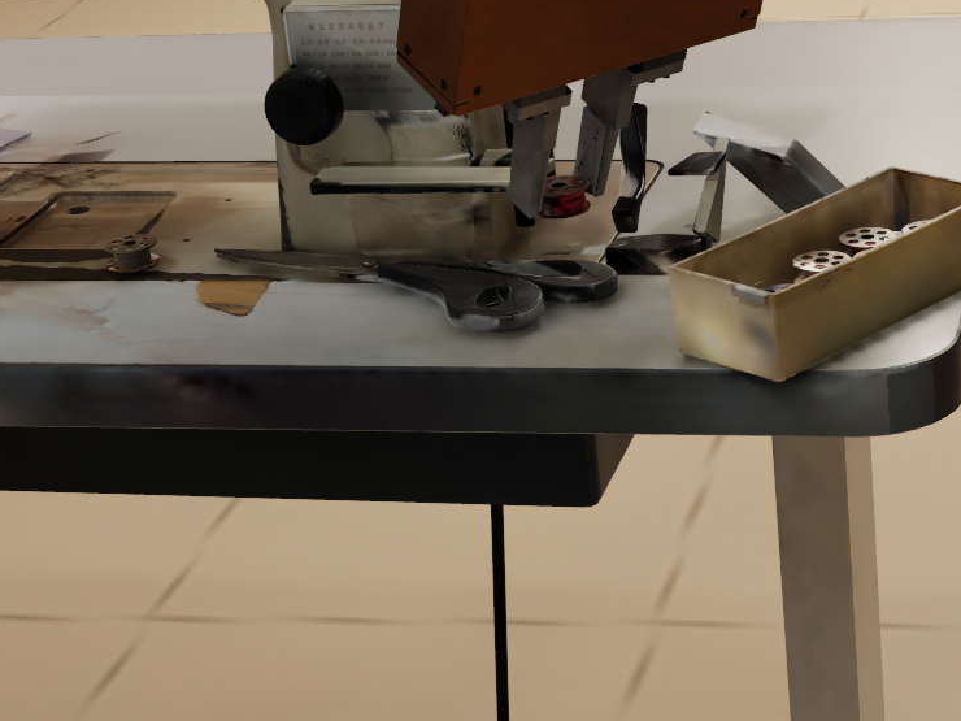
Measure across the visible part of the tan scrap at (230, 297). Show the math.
Actual size ≈ 2.9 cm
Endpoints: (200, 299), (259, 297)
Apparent size = sqrt((259 - 200)^2 + (299 - 297)^2) = 59 px
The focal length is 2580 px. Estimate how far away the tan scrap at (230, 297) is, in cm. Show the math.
Distance = focal length * actual size / apparent size = 2580 * 2.9 / 59 = 126.8 cm
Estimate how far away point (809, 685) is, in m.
1.449
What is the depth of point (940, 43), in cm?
151.8
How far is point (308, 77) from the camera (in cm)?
121.2
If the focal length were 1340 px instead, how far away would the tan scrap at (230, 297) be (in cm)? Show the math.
Distance = focal length * actual size / apparent size = 1340 * 2.9 / 59 = 65.9 cm
